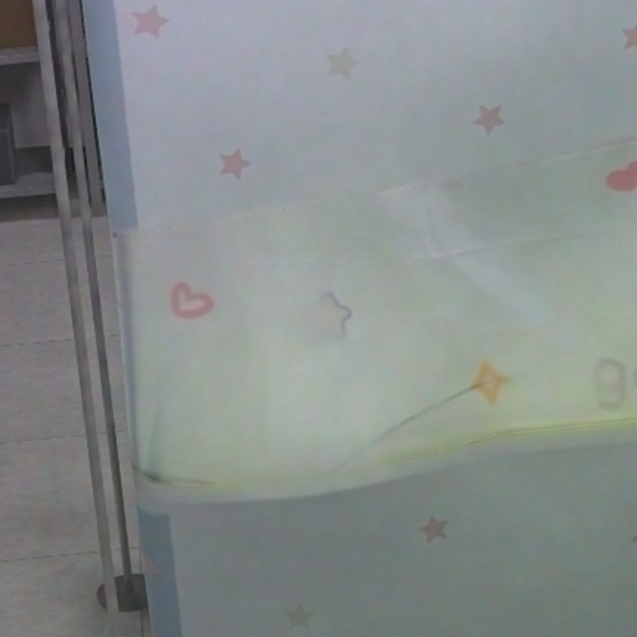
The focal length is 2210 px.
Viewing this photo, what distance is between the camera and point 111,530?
4.955 m

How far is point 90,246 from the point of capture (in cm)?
436.4

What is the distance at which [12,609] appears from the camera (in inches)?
183.48

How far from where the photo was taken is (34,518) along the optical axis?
16.510ft

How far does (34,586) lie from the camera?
4.746 m

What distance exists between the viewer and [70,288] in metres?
3.394

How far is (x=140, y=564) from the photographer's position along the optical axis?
4.803m

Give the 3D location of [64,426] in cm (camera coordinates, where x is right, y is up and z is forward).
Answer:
(-62.7, -26.7, 546.5)

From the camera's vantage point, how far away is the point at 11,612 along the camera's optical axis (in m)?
4.650

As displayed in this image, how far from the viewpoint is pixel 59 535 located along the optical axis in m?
4.946

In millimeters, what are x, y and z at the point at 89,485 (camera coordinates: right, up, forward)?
(-534, -390, 5162)

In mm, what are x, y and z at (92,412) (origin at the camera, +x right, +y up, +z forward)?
(-355, -147, 3478)
